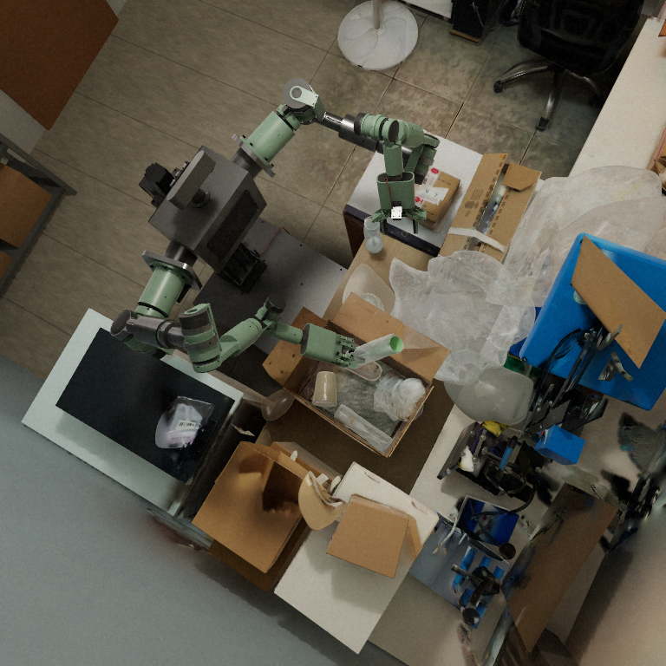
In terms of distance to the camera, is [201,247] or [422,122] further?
[422,122]

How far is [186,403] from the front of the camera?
6.240 feet

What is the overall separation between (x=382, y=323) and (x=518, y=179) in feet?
2.273

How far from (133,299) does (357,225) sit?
1.514m

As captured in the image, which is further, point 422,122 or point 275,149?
point 422,122

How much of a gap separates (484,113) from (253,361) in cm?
184.2

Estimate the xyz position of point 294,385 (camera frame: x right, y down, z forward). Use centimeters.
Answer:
(-13.2, 18.0, 189.9)

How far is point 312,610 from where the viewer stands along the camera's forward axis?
150.1cm

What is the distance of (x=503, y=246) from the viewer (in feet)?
6.111

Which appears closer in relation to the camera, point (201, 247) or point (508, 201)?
point (201, 247)

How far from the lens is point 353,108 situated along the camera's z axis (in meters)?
3.132

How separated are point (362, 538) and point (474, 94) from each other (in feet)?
8.436

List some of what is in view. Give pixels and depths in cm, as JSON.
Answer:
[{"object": "black machine", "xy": [127, 385], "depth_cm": 195.0}, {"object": "brown carton", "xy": [262, 526], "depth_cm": 152.6}, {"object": "black office chair", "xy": [588, 31], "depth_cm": 236.4}]

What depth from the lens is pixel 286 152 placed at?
3130mm

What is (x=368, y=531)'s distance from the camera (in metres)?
1.408

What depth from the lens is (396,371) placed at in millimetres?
1982

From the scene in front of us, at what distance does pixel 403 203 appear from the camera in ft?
4.958

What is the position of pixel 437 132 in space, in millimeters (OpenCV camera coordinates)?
(574, -1103, 3047)
